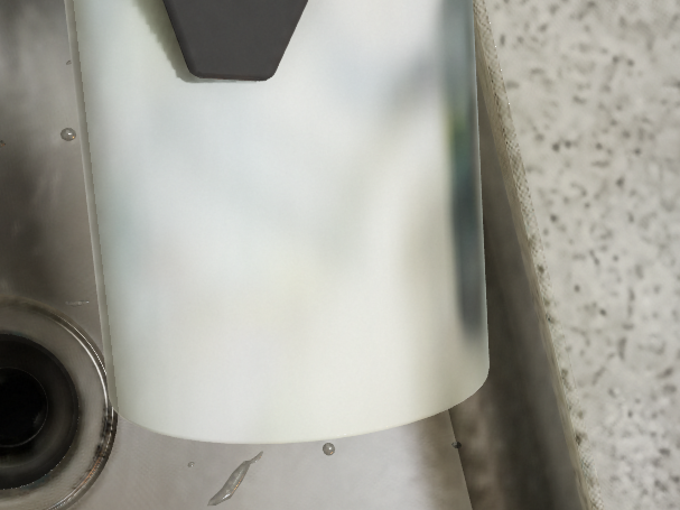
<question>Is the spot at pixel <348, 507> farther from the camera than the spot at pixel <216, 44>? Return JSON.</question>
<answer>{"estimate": true}</answer>
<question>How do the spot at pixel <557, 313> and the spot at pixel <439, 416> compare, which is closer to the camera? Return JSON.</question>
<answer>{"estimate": "spot at pixel <557, 313>"}</answer>
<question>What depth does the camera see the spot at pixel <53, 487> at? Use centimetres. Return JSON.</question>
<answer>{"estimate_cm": 66.8}</answer>
